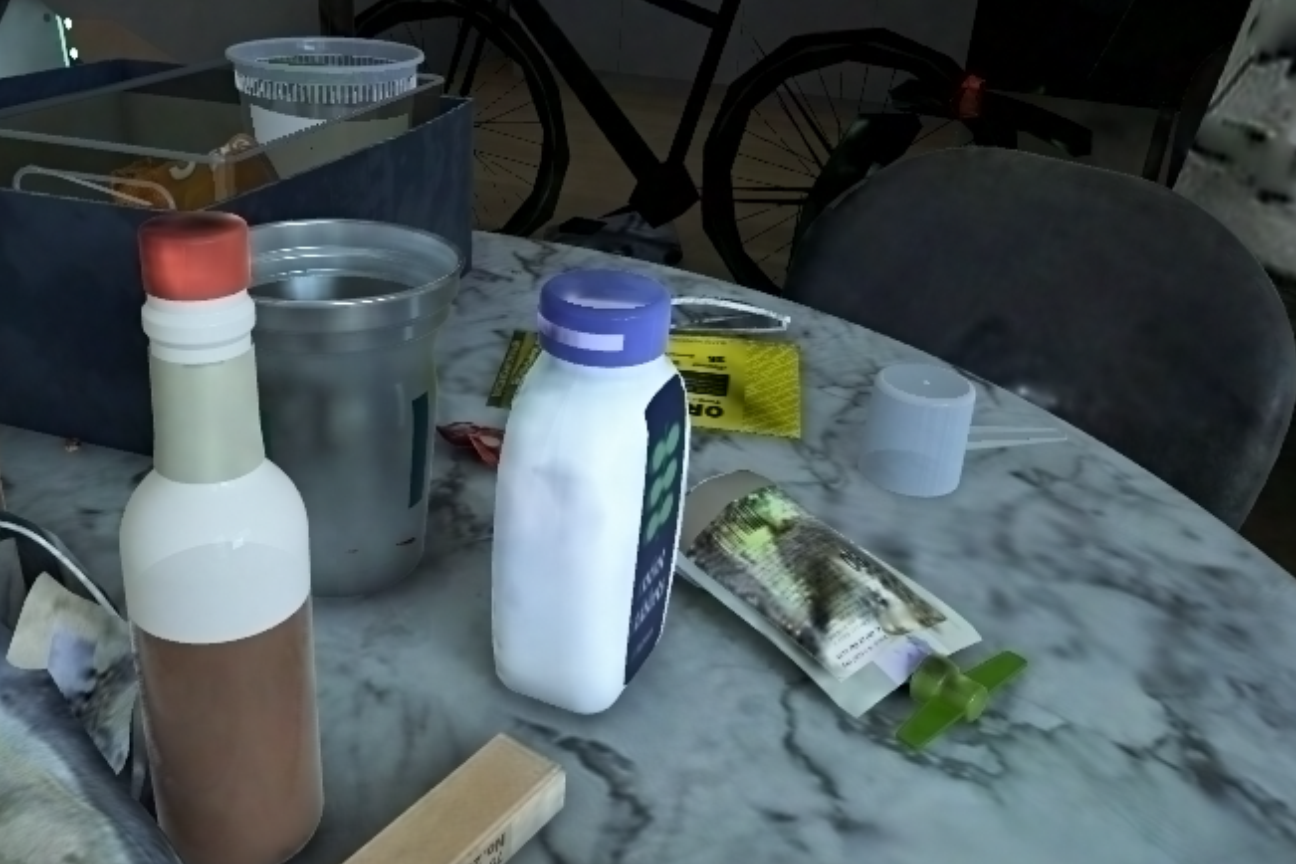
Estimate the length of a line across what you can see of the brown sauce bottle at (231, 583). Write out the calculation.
Actual span ≈ 4.4 cm
Edge pixels: (125, 590), (310, 579)
Span in pixels = √((310 - 125)² + (590 - 579)²) = 185 px
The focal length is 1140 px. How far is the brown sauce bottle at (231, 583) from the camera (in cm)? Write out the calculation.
Distance from the camera = focal length · actual span / span in pixels = 1140 · 4.4 / 185 = 27.1 cm
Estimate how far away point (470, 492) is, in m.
0.503
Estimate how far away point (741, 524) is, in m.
0.436
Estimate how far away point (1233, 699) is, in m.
0.397
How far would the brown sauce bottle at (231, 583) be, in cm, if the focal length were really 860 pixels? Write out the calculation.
Distance from the camera = focal length · actual span / span in pixels = 860 · 4.4 / 185 = 20.5 cm
